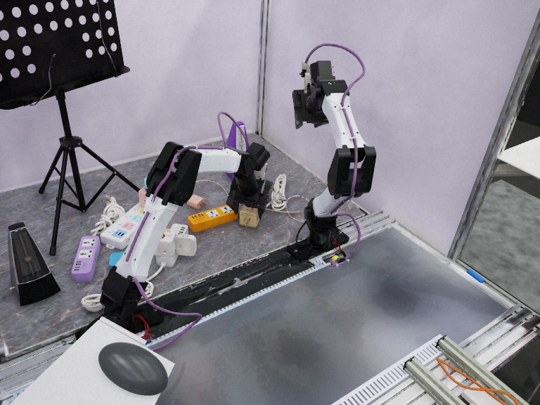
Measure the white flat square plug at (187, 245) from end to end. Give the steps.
True size ≈ 6.0 cm
Edges: (175, 245), (196, 245)
Apparent size = 196 - 175 = 21 px
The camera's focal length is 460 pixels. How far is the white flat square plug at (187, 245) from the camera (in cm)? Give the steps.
Distance from the camera = focal length × true size / apparent size = 460 × 6.0 / 21 = 131.4 cm
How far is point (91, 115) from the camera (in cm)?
163.2
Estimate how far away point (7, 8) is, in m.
1.035
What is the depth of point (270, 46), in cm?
185.9
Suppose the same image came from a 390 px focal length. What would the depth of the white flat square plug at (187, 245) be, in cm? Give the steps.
Distance from the camera = focal length × true size / apparent size = 390 × 6.0 / 21 = 111.4 cm
